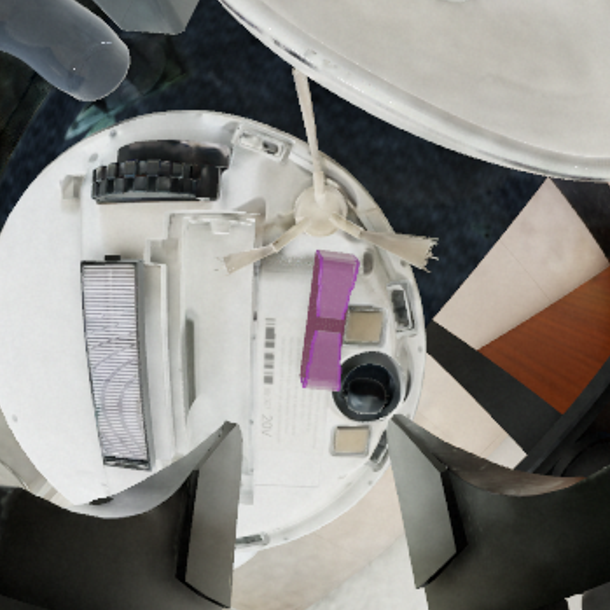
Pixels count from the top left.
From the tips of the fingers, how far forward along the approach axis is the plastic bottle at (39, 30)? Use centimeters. Something like 15.4 centimeters.
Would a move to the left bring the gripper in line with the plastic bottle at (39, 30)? yes
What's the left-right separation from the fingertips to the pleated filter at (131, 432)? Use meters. Estimate: 0.121 meters to the left.
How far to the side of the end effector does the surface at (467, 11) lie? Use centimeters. About 14.8 centimeters to the right.
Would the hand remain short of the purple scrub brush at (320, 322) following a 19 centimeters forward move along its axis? no
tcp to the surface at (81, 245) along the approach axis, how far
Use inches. 5.1 inches in the pointing direction.
